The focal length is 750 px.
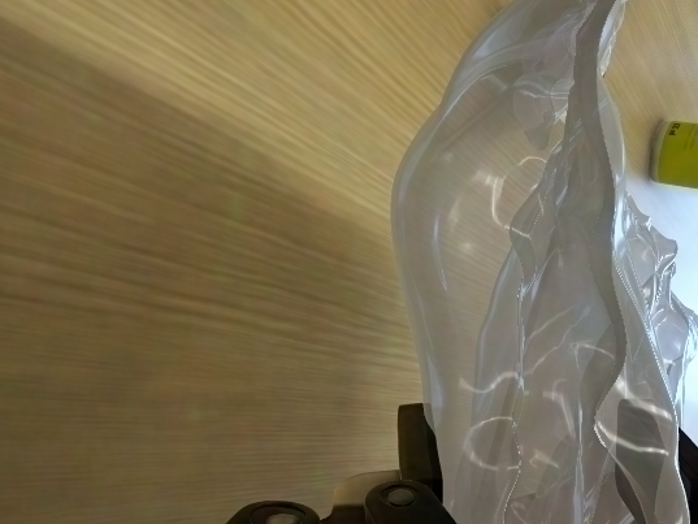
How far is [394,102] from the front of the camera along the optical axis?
1.223 ft

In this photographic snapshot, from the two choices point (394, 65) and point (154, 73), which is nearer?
point (154, 73)

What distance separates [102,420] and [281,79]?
146mm

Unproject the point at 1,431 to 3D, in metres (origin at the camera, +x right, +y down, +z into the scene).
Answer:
(-0.107, 0.052, 0.237)

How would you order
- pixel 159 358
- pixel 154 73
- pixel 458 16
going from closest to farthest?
pixel 154 73 → pixel 159 358 → pixel 458 16

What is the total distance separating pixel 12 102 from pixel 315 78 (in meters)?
0.135

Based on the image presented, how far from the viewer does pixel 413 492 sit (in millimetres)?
118

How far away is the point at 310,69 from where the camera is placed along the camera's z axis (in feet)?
1.038

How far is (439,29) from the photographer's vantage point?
393mm

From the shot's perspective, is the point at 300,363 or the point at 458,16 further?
the point at 458,16

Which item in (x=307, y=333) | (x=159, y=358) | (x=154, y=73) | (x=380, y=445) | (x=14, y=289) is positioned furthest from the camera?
(x=380, y=445)

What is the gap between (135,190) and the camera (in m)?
0.258

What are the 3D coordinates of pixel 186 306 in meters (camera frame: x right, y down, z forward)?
(-0.062, 0.017, 0.288)

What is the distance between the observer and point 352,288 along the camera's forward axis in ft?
1.242

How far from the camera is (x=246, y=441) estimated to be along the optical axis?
0.336 m

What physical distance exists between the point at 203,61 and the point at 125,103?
0.119 feet

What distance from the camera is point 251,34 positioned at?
285 mm

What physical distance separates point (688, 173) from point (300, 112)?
584 mm

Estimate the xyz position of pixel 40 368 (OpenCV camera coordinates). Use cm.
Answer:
(-9.8, 3.4, 24.3)

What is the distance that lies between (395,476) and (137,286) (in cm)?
15.9

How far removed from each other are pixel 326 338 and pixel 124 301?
0.418 ft

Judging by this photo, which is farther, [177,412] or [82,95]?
[177,412]

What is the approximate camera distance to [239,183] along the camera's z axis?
0.297 metres
